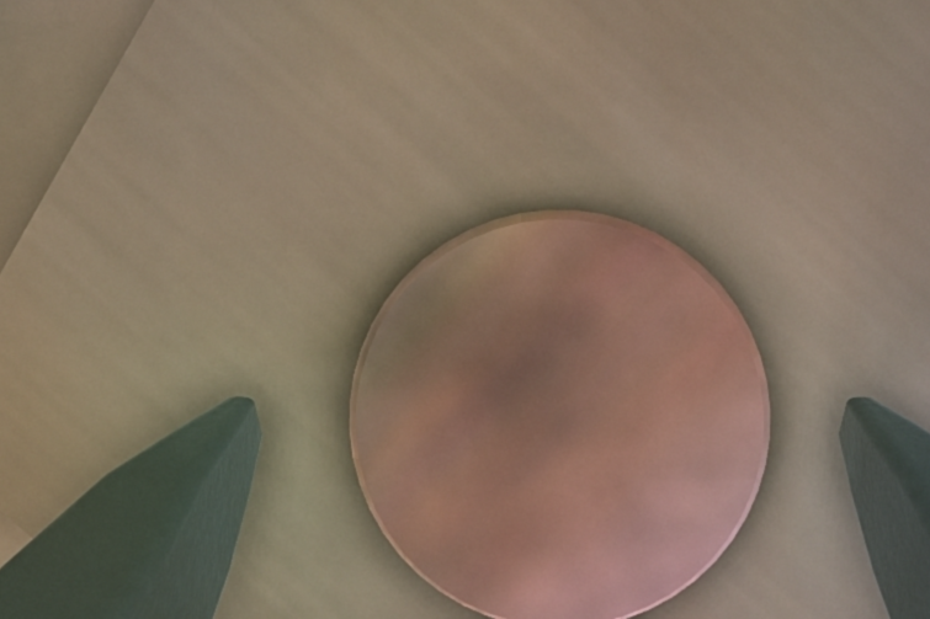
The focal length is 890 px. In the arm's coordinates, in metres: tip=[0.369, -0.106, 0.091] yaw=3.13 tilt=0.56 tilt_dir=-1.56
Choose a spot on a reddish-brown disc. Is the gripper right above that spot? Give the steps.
Reddish-brown disc: pixel (610, 377)
Going straight down, the gripper lands at: (551, 423)
Gap right in the image ≈ 0.009 m
Gap up in the image ≈ 0.006 m
Image right, in the arm's axes = (cos(yaw), sin(yaw)) = (cos(3.13), sin(3.13)) = (-1.000, 0.012)
Image up, in the arm's axes = (-sin(yaw), cos(yaw)) = (-0.012, -1.000)
Move = gap right · image right + gap up · image up = 0.009 · (-1.000, 0.012) + 0.006 · (-0.012, -1.000) = (-0.009, -0.006) m
Target = tip + move = (0.369, -0.106) + (-0.009, -0.006) = (0.360, -0.112) m
Distance to move = √((-0.009)² + (-0.006)²) = 0.011 m
Lined up (within 0.02 m)? 0.011 < 0.02, so yes
